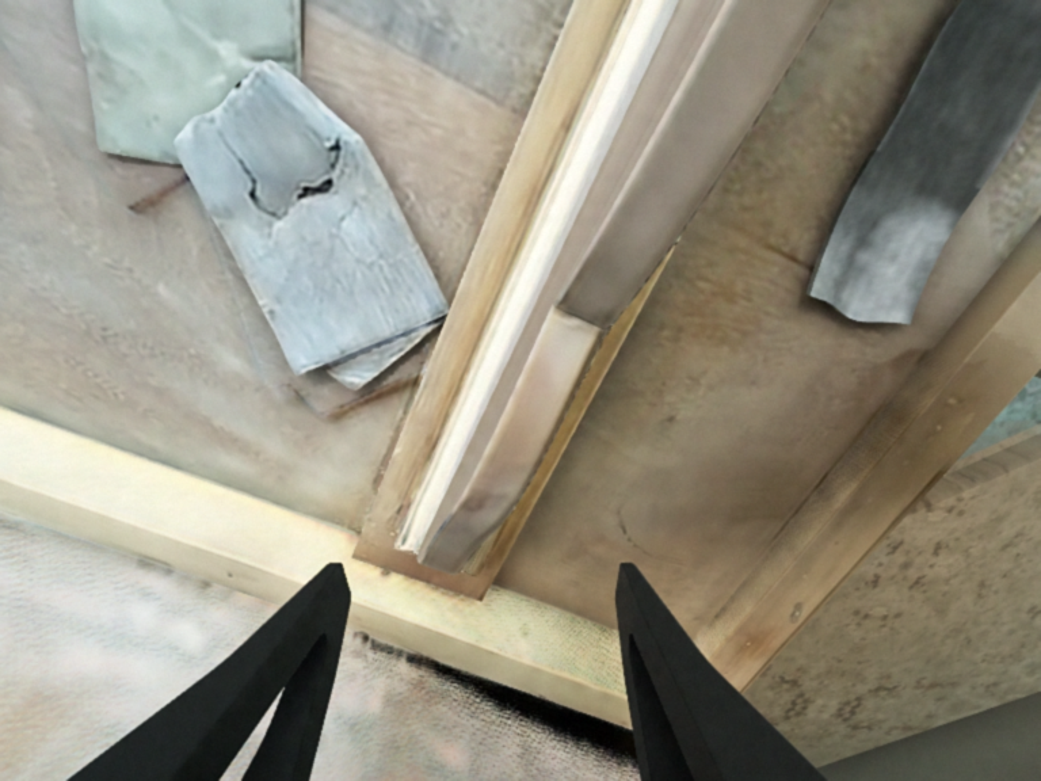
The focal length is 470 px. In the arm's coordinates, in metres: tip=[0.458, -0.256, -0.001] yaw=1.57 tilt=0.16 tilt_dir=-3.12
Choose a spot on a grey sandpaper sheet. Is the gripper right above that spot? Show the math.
Grey sandpaper sheet: at (1001, 71)
Going straight down, the gripper lands at: (489, 508)
Error right in the image: about 0.179 m
Error up in the image: about 0.130 m
Image right, in the arm's axes = (cos(yaw), sin(yaw)) = (cos(1.57), sin(1.57)) = (0.001, 1.000)
Image up, in the arm's axes = (-sin(yaw), cos(yaw)) = (-1.000, 0.001)
Move = error right * image right + error up * image up = 0.179 * (0.001, 1.000) + 0.130 * (-1.000, 0.001) = (-0.130, 0.179) m
New position = tip + move = (0.458, -0.256) + (-0.130, 0.179) = (0.328, -0.077) m
Length of the move = sqrt((-0.130)^2 + 0.179^2) = 0.221 m
Lined up (within 0.02 m)? 0.221 >= 0.02, so no
